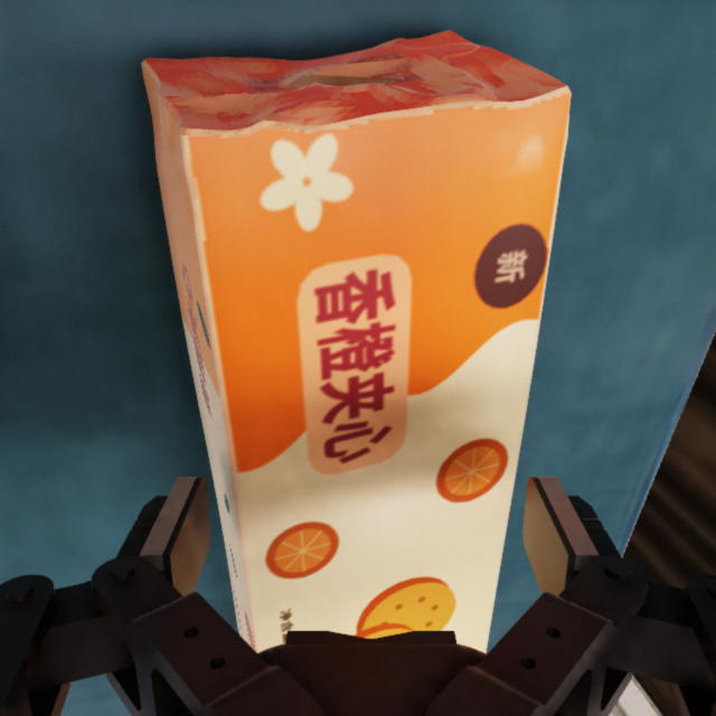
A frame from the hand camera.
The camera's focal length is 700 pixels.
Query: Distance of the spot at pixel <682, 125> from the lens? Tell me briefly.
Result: Its depth is about 23.8 cm.
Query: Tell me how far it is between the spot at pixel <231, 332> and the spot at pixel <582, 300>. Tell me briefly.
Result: That's roughly 16.2 cm.
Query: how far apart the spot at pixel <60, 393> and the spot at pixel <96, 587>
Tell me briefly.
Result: ~9.0 cm
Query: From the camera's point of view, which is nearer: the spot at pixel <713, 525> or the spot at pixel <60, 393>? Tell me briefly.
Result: The spot at pixel <60, 393> is in front.
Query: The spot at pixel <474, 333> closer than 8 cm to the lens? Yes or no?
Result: No.
